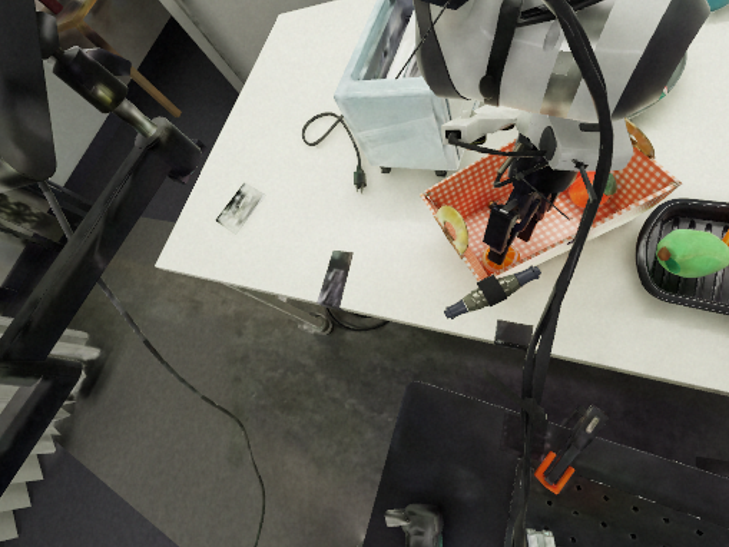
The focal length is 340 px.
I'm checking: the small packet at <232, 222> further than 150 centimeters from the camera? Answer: No.
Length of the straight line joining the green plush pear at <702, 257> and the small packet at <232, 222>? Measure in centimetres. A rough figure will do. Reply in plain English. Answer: It's about 84 centimeters.
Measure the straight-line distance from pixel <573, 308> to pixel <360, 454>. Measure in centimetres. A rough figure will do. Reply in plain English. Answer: 105 centimeters
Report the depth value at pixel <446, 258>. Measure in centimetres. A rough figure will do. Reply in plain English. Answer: Maybe 59 centimeters.
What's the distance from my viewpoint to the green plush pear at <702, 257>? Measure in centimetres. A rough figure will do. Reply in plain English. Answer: I'd estimate 40 centimeters.
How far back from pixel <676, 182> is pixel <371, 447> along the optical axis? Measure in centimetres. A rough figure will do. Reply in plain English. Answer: Just about 86 centimeters.
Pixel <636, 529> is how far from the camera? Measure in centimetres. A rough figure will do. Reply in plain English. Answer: 35 centimeters or so.
